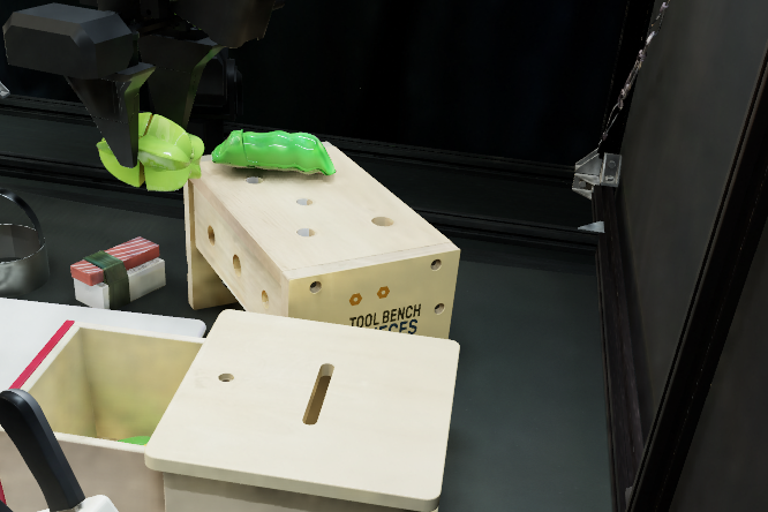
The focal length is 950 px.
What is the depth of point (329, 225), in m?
0.661
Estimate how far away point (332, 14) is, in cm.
106.0
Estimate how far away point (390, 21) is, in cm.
103.8
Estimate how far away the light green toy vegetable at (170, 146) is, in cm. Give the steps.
Real size ≈ 4.4 cm
Edge pixels: (168, 191), (172, 121)
Apparent size = sqrt((172 - 168)^2 + (191 - 121)^2) = 70 px
Distance = focal length * real size / apparent size = 950 * 4.4 / 70 = 59.7 cm
